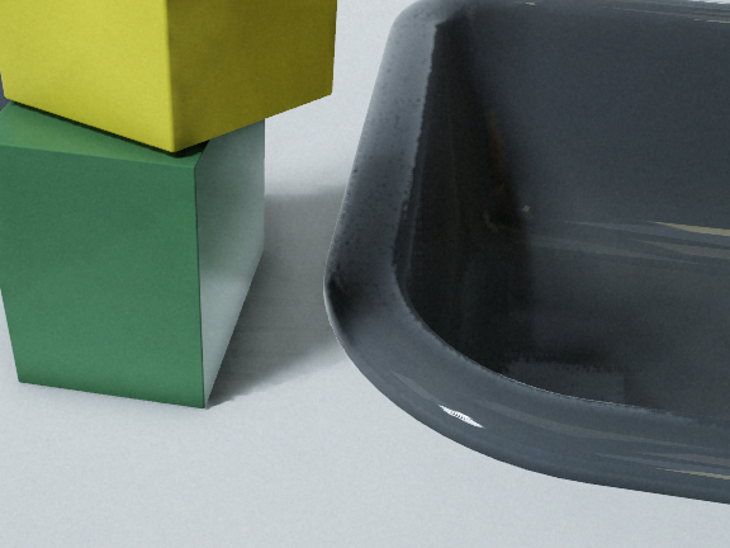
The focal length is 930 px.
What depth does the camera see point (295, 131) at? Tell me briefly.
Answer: Approximately 188 mm.
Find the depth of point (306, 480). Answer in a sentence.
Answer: It's about 114 mm away.
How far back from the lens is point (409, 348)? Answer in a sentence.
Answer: I'd estimate 128 mm.
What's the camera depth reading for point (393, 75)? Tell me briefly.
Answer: Roughly 202 mm from the viewpoint.
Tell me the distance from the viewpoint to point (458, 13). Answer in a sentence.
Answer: I'd estimate 245 mm.
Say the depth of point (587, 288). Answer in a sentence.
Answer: It's 255 mm away.
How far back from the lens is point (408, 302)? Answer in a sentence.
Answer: The depth is 139 mm.
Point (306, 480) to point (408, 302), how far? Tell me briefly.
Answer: Best guess: 36 mm.
